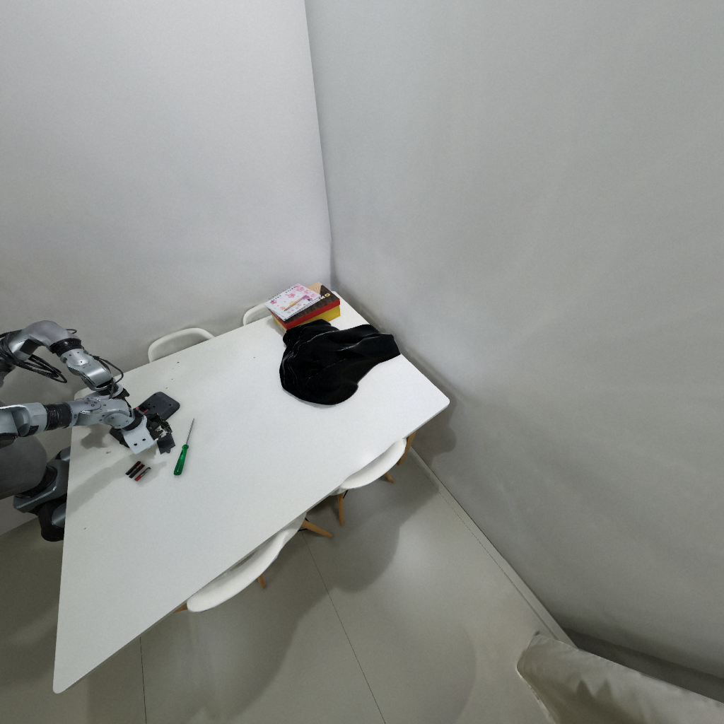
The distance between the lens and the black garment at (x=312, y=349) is 92.1 cm.
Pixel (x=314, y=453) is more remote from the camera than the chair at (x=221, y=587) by 21.3 cm.
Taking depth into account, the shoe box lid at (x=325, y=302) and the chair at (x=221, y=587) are 99.9 cm apart.
